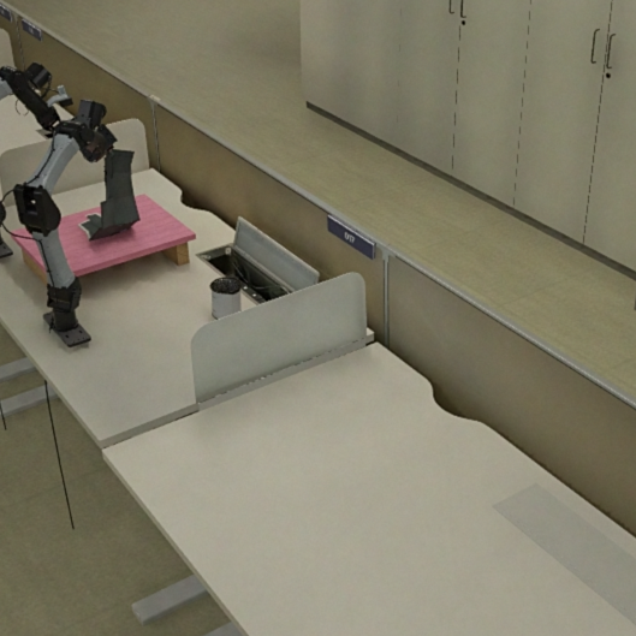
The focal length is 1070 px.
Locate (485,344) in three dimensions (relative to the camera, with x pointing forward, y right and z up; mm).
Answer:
(2660, 414, -66)

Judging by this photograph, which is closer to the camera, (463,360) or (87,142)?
(463,360)

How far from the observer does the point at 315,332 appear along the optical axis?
289.8 centimetres

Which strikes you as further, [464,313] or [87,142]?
[87,142]

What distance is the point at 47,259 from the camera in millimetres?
2911

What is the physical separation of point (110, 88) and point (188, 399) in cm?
189.8

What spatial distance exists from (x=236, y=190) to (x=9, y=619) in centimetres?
150.0

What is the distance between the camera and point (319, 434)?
8.818ft

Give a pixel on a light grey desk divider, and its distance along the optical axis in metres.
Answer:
(233,349), 2.760 metres

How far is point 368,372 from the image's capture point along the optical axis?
2913mm

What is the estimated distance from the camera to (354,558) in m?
2.322

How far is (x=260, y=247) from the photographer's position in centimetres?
337.1

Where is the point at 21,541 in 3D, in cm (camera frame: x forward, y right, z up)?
(343.4, -93.9, -70.7)

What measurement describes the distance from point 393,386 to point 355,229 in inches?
18.33

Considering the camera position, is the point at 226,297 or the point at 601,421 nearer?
the point at 601,421

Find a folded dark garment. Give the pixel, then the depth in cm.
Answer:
(112, 221), 327.1 cm

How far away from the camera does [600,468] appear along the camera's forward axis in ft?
7.996

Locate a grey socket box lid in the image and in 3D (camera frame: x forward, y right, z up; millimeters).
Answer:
(248, 238), at (3424, -223, 253)

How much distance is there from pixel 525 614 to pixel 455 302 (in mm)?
836

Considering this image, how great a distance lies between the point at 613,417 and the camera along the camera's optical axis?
2.344 m
